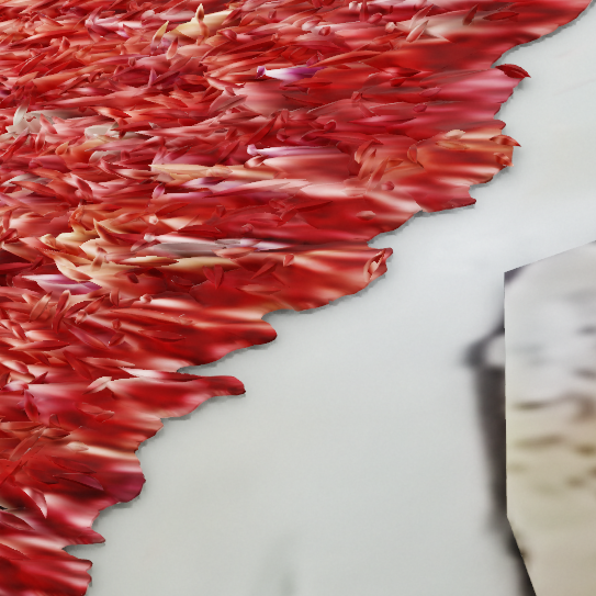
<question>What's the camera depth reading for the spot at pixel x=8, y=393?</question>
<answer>~42.2 cm</answer>
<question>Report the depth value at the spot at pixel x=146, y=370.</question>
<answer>~41.0 cm</answer>
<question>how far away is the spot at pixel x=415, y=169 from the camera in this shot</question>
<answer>~43.8 cm</answer>
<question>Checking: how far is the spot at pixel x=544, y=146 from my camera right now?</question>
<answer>~43.8 cm</answer>
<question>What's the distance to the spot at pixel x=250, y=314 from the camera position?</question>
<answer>~42.6 cm</answer>
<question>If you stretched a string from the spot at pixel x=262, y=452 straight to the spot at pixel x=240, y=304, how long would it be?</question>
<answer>~6.8 cm</answer>
